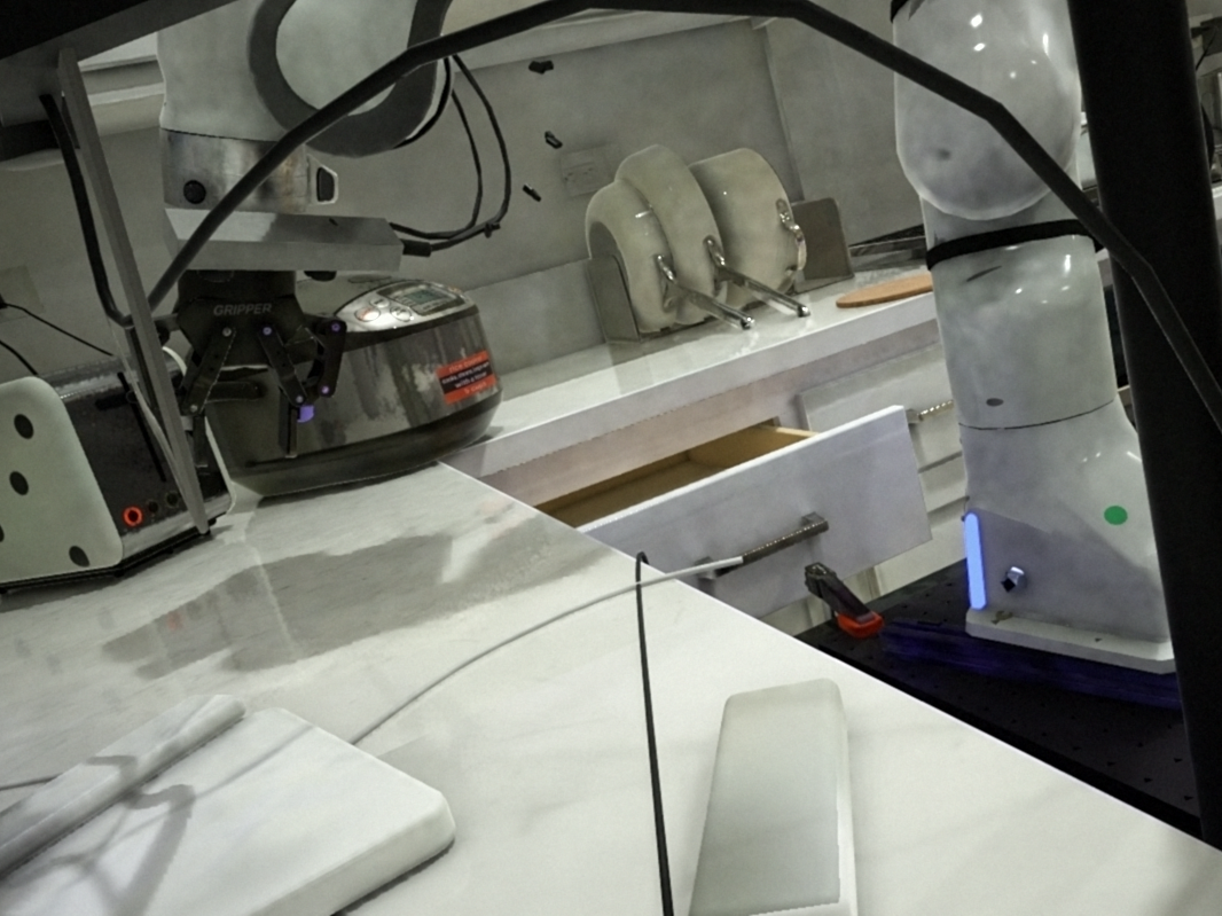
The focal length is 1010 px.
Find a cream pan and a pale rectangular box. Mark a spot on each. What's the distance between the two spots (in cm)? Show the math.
Cream pan: at (651, 275), depth ≈ 160.8 cm
Pale rectangular box: at (792, 775), depth ≈ 28.7 cm
Offset in the image plane ≈ 39.5 cm
Depth offset = 160.8 - 28.7 = 132.1 cm
Distance = √(offset in the image plane² + depth offset²) = √(39.5² + 132.1²) = 137.9 cm
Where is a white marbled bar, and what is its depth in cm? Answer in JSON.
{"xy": [173, 730], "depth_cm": 42.8}
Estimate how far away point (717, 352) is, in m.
1.34
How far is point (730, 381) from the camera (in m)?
1.25
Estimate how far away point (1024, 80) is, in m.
0.55
